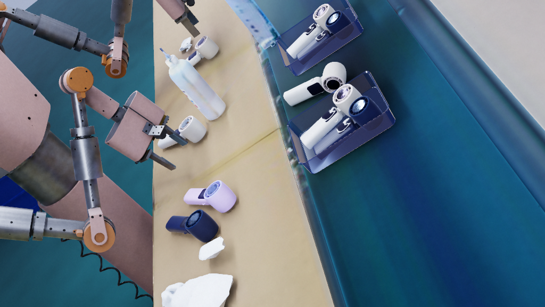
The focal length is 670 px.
Input: How far back from the lens is the white handheld fan at (192, 126)?
Output: About 173 cm.
Input: Please estimate how far the dark blue handheld fan at (177, 224) lies from the white handheld fan at (192, 126).
Output: About 32 cm.
Input: Compute the depth of the spot at pixel (279, 129) in camera coordinates.
Output: About 158 cm.
Input: Say the depth of the spot at pixel (223, 41).
Output: About 209 cm.
Input: Is the spot at pixel (119, 55) or the spot at pixel (248, 114) the nearer one?
Output: The spot at pixel (248, 114).
Input: Is the dark blue handheld fan at (177, 224) less than 200 cm away from where the picture was taken? (yes/no)
Output: Yes.
